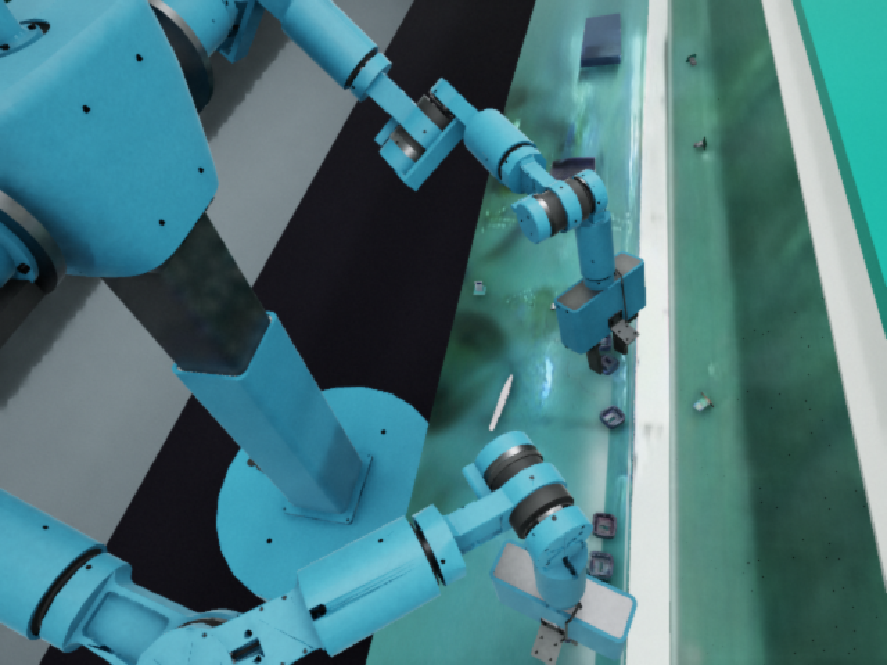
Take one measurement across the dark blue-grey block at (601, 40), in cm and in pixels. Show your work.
True span ≈ 9.7 cm
Edge pixels: (583, 40), (620, 40)
Apparent span = 620 − 583 = 37 px
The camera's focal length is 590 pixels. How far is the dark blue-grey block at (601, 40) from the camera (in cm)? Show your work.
Distance from the camera = focal length × true span ÷ apparent span = 590 × 9.7 ÷ 37 = 154.7 cm
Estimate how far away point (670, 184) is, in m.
1.219
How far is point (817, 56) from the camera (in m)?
0.572
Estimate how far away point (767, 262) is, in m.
1.048
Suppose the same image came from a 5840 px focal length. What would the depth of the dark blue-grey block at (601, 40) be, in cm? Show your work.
Distance from the camera = focal length × true span ÷ apparent span = 5840 × 9.7 ÷ 37 = 1531.0 cm
